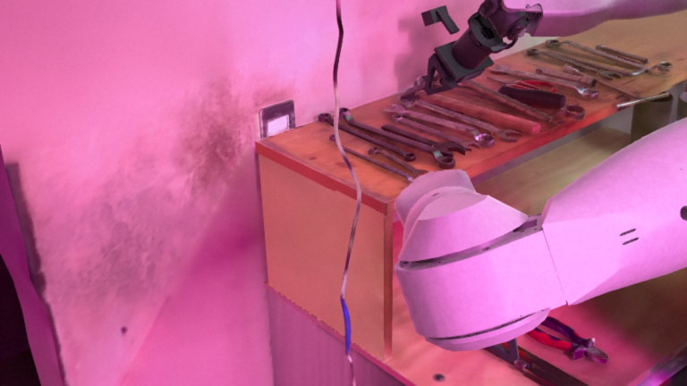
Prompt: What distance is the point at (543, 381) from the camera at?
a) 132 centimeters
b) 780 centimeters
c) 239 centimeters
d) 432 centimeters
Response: a) 132 centimeters

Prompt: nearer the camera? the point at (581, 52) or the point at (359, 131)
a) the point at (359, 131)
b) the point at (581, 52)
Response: a) the point at (359, 131)

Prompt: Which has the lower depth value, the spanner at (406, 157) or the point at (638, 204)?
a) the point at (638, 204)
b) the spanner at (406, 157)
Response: a) the point at (638, 204)

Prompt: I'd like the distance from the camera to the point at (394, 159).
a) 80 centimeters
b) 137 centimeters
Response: b) 137 centimeters

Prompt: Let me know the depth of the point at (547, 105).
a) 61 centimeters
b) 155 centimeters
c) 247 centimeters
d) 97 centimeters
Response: b) 155 centimeters

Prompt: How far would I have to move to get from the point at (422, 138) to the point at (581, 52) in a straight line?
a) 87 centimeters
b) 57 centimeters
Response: b) 57 centimeters

